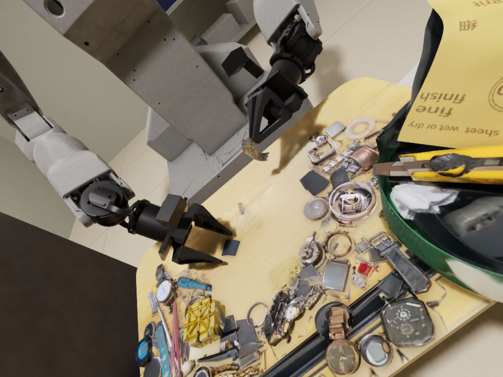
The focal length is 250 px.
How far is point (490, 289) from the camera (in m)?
0.220
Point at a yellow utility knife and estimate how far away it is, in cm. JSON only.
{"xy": [430, 168], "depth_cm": 26.0}
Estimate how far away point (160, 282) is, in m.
0.517
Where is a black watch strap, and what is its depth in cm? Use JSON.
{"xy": [415, 280], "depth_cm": 26.7}
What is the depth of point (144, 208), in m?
0.424
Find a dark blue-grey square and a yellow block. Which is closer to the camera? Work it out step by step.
Dark blue-grey square: at (234, 245), depth ≈ 45.8 cm
Yellow block: at (202, 315), depth ≈ 38.4 cm
Depths: 38.4 < 45.8
Closer to the camera: yellow block
